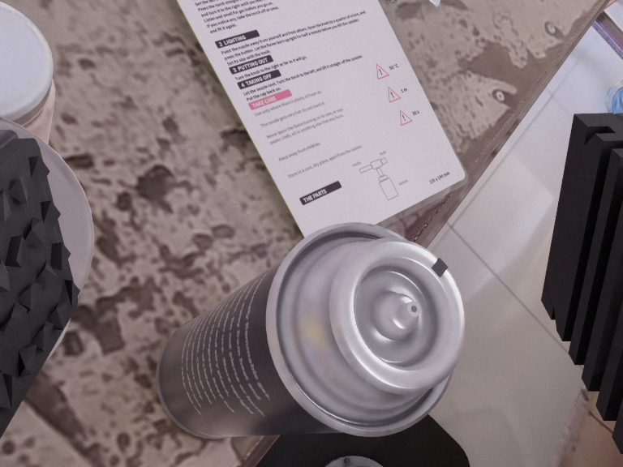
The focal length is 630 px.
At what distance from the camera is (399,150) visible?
16.16 inches

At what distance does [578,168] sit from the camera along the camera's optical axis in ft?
0.214

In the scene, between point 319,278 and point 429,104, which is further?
point 429,104

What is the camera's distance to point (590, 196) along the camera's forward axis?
0.063 meters

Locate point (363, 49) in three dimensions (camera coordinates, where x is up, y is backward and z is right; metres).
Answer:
(0.122, -0.417, 0.034)

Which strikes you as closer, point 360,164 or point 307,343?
point 307,343

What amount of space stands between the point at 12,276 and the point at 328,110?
339 millimetres

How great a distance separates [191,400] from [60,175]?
10.9cm

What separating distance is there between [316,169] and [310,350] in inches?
8.38

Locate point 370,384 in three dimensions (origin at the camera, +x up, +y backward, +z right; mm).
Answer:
(-41, -170, 16)

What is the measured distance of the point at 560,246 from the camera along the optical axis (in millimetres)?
71

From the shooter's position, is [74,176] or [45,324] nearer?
[45,324]

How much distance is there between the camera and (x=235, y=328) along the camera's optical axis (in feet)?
0.680

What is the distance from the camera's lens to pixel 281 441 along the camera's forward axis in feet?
3.673

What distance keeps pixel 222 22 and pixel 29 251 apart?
0.337 metres

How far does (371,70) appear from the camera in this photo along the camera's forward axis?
0.417 m

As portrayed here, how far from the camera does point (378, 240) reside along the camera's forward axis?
6.94 inches
